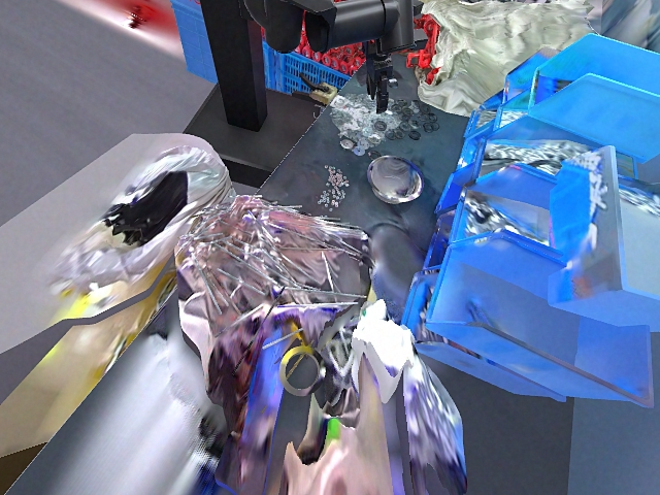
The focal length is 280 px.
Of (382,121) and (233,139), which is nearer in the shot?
(382,121)

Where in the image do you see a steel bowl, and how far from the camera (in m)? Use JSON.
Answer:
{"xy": [405, 183], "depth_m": 0.969}

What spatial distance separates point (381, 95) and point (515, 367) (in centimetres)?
77.3

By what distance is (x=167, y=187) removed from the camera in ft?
3.25

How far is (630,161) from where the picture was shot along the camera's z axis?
70.7 centimetres

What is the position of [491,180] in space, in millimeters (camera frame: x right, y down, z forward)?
(400, -165, 701)

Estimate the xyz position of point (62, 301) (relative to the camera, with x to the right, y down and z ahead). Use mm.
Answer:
(-739, 149, 781)

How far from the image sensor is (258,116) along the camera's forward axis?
1.33 m

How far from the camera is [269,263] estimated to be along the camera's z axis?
74.5 cm

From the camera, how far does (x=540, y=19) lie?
107.8 centimetres

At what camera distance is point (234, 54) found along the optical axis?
1.08 meters

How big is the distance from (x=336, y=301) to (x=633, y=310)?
1.840 feet

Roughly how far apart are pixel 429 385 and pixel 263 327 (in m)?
0.40

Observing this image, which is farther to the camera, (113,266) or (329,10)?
(113,266)

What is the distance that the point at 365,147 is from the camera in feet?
3.33

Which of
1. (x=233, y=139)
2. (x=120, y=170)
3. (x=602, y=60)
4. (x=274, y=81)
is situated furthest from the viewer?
(x=274, y=81)

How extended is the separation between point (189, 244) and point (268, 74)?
1.39 m

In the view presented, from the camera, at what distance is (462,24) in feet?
3.72
